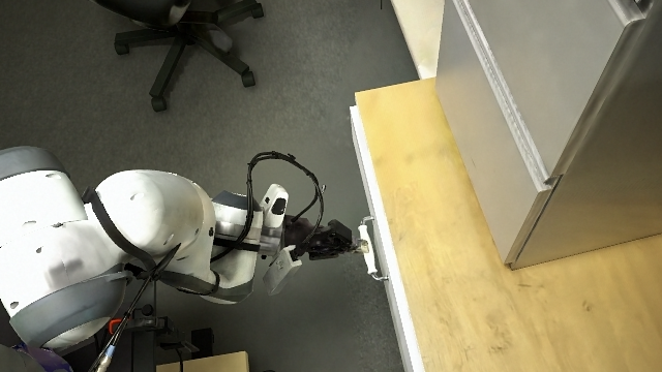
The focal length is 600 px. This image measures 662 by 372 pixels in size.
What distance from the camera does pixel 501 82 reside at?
32.01 inches

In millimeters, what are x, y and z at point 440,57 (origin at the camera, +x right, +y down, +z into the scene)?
(197, -233, 1086)

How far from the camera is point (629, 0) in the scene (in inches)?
20.01

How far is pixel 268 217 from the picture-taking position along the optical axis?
1.069 meters

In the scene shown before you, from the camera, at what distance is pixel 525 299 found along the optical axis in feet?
3.342

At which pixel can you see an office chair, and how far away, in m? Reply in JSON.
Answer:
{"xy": [181, 26], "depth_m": 2.360}

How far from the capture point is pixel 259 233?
0.991 m

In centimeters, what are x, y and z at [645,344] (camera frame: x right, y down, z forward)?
(50.7, 25.6, 96.8)

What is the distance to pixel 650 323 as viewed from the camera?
98.3cm

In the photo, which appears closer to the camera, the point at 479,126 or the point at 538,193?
the point at 538,193

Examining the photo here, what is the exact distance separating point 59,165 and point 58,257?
11.2 cm

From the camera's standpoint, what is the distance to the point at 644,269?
1026 mm

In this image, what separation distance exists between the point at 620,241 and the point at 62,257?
88.4cm

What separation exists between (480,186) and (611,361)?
0.346 meters

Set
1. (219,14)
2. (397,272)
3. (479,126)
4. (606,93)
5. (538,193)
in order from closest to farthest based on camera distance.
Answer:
(606,93), (538,193), (479,126), (397,272), (219,14)

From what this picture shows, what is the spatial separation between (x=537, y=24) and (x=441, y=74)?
44.4 cm

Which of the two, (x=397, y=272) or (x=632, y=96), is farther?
(x=397, y=272)

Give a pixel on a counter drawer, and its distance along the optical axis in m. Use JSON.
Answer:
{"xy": [409, 338], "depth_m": 1.034}

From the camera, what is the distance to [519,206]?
85.3 centimetres
